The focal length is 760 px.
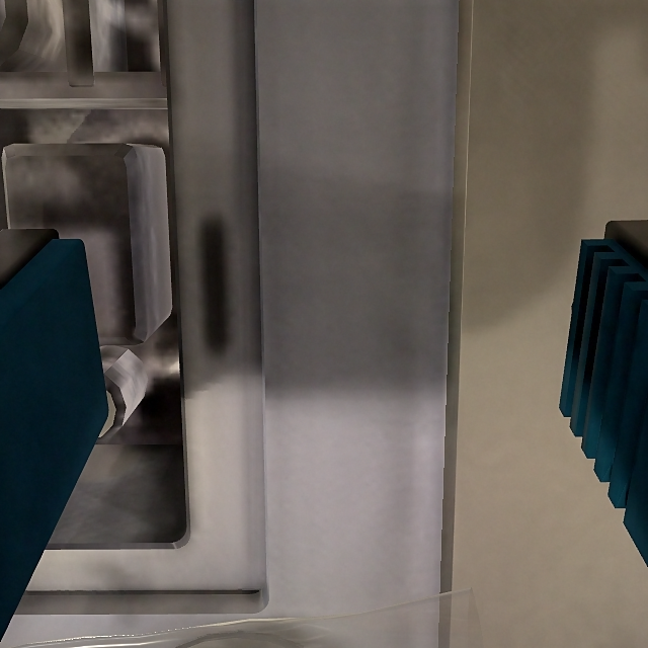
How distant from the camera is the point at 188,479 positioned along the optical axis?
0.083m

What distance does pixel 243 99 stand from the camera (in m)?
0.074

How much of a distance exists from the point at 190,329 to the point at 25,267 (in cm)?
1.7

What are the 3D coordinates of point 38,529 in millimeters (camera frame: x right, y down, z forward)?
(-24, 18, 65)

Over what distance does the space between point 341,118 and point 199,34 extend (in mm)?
16

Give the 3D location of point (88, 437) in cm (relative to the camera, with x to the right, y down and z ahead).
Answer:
(-2.4, 1.2, 7.9)

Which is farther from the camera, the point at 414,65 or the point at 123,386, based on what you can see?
the point at 123,386

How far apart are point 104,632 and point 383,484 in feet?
0.115

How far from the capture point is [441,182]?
74mm

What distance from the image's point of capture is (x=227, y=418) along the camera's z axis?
8.2 cm

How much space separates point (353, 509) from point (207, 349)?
0.075 ft

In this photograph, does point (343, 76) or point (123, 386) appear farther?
point (123, 386)

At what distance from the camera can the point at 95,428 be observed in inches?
3.22

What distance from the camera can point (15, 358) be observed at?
0.061 metres

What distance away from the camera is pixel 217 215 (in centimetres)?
7.7

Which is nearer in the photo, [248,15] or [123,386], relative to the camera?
[248,15]

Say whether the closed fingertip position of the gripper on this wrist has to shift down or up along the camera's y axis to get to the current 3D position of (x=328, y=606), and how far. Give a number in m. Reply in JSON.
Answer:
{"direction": "down", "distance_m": 0.031}

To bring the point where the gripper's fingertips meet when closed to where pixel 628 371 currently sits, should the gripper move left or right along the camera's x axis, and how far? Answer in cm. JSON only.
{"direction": "right", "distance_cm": 2.6}

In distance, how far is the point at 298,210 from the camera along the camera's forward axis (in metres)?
0.074

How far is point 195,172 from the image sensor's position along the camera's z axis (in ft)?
0.249

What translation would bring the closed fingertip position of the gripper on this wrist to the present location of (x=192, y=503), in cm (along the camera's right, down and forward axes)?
(-1.5, 1.9, 0.0)

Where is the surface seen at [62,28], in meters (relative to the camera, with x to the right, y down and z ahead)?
(-0.030, -0.034, 0.088)

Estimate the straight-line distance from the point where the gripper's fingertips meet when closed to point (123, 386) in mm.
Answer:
29

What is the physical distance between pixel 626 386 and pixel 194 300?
0.043 meters

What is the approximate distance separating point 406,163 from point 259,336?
0.076ft
